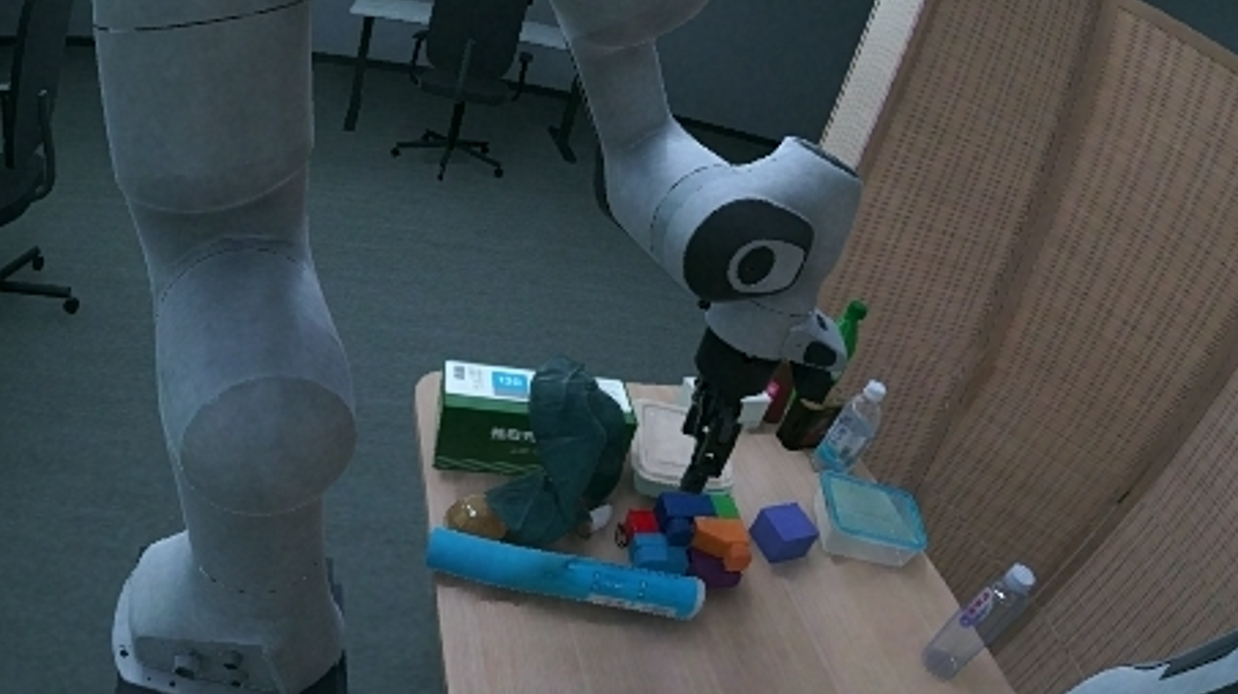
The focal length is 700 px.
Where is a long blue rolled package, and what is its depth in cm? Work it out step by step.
Location: (621, 588)
Edge pixels: (429, 549), (702, 602)
Size in the image = sqrt((702 - 429)^2 + (602 - 549)^2) = 278 px
Physical size: about 29.0 cm
Distance = focal length * physical size / size in the image = 700 * 29.0 / 278 = 73.0 cm
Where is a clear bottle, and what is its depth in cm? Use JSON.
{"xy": [955, 657], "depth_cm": 72.3}
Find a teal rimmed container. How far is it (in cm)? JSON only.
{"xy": [889, 509], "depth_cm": 92.0}
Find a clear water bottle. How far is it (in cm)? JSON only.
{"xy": [843, 433], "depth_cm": 99.0}
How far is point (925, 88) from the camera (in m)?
1.071
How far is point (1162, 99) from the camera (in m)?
1.075
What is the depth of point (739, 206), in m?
0.470
